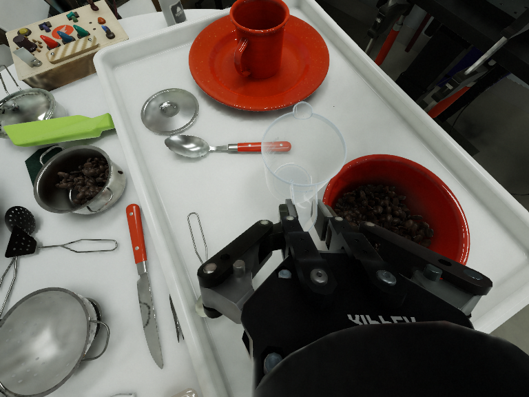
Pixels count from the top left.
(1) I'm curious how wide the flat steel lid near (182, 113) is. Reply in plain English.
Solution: The real-world width of the flat steel lid near (182, 113) is close to 10.0 cm.
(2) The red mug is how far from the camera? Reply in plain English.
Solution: Relative to the camera, the red mug sits at a depth of 26.5 cm.
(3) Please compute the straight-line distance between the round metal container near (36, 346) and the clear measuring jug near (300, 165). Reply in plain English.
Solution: The round metal container near (36, 346) and the clear measuring jug near (300, 165) are 38.3 cm apart.
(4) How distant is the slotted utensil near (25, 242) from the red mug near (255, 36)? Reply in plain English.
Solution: Straight-line distance, the red mug near (255, 36) to the slotted utensil near (25, 242): 43.3 cm.
